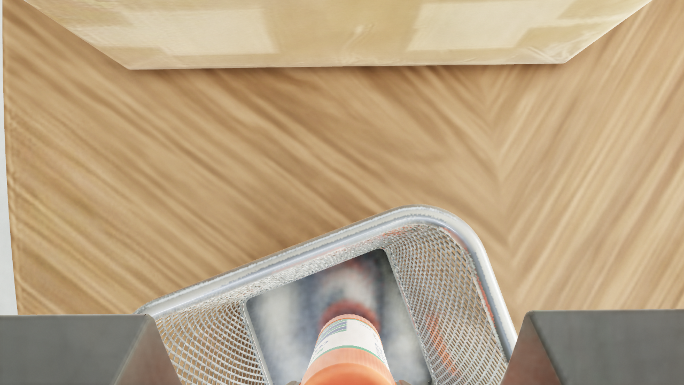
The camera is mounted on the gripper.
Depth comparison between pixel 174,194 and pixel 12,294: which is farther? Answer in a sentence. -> The farther one is pixel 12,294.
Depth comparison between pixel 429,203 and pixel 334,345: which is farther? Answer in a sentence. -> The farther one is pixel 429,203.
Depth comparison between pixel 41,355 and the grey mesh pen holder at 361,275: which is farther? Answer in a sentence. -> The farther one is the grey mesh pen holder at 361,275.
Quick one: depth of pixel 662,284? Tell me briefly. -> Looks like 25.0 cm.
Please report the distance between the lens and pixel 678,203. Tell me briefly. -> 25.1 cm or so.
